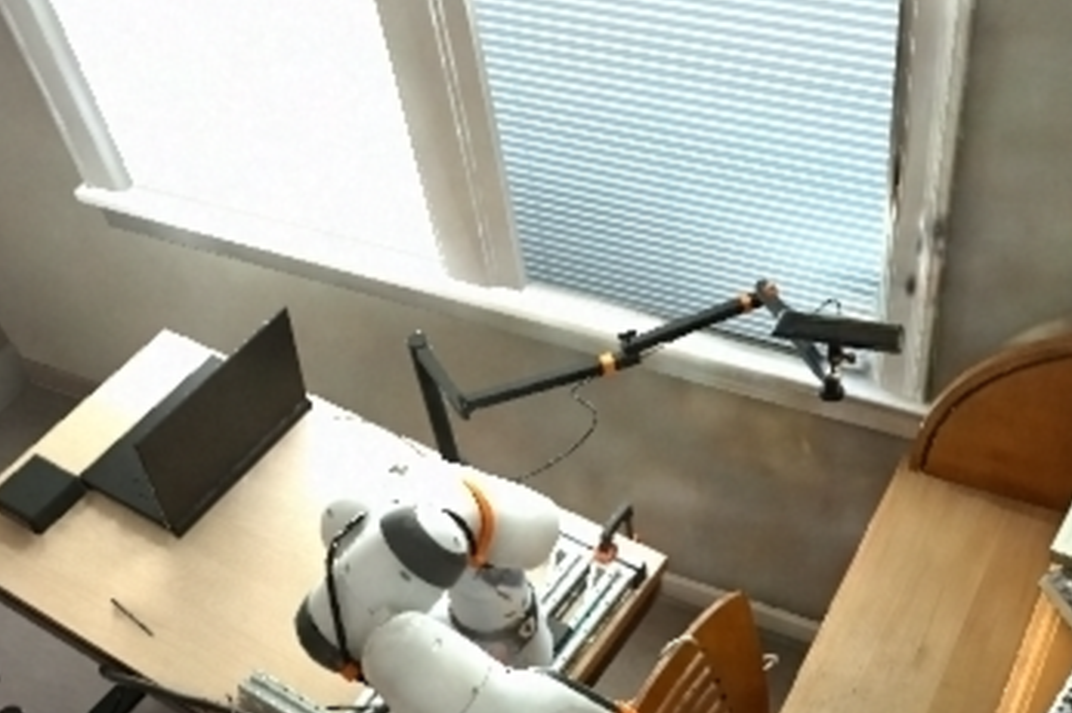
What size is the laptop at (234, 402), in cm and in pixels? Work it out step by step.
Actual size ≈ 41.4 cm
Edge pixels: (126, 510), (294, 343)
Apparent size = √((294 − 126)² + (510 − 343)²) = 237 px
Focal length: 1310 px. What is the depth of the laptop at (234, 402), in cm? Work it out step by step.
Depth = focal length × actual size / apparent size = 1310 × 41.4 / 237 = 228.8 cm
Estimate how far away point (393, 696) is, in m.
1.331
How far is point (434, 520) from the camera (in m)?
1.375
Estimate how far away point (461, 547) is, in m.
1.390
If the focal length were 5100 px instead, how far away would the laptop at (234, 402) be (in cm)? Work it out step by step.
Depth = focal length × actual size / apparent size = 5100 × 41.4 / 237 = 890.9 cm
